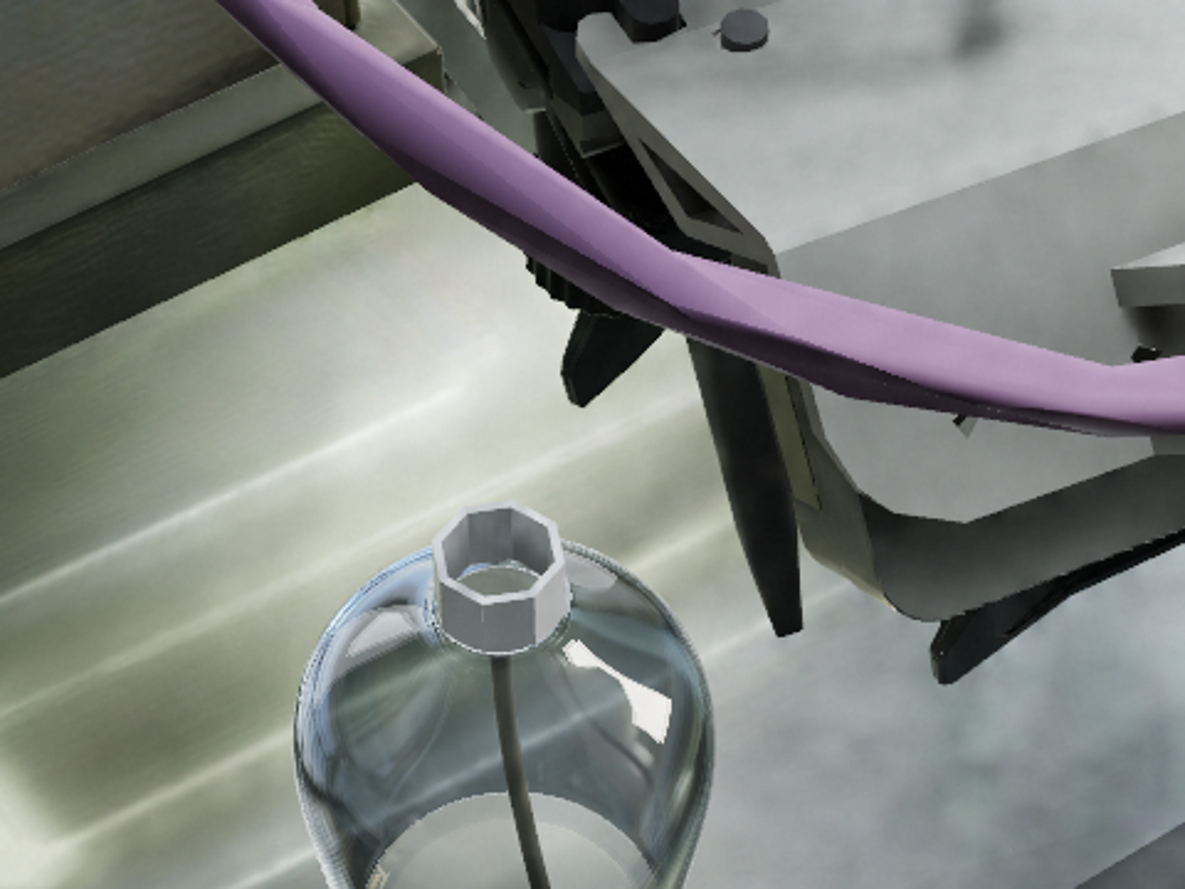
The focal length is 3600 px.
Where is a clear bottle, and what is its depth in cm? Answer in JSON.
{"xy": [408, 769], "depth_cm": 57.0}
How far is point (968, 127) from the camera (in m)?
0.358
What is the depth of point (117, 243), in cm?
72.9
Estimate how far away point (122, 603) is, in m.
0.698
